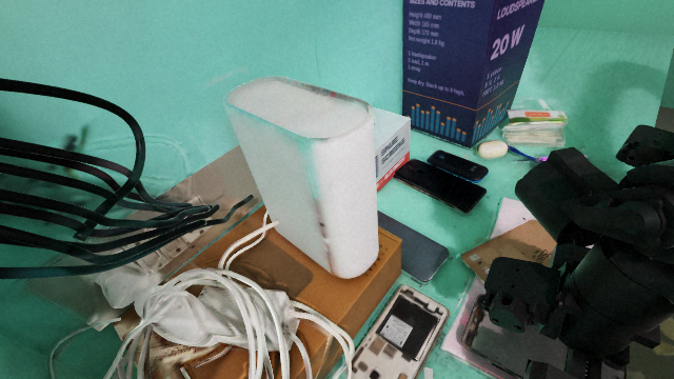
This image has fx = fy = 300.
What's the z-distance of the spot at (x=328, y=207) from the camera? Answer: 27.8 centimeters.
Tell me: the black cables at pixel (x=50, y=154) or the black smartphone at pixel (x=442, y=181), which is nearer the camera? Answer: The black cables.
Estimate how far from the lens the spot at (x=297, y=159) is. Answer: 25.4 centimeters.
What's the distance from my viewpoint to the spot at (x=528, y=240)? Answer: 46.6 centimeters.
Which is closer to where the photo was taken from, the spot at (x=670, y=157) or the spot at (x=316, y=212)? Answer: The spot at (x=316, y=212).
Let me know the depth of the spot at (x=478, y=93). Answer: 56.3 centimeters.
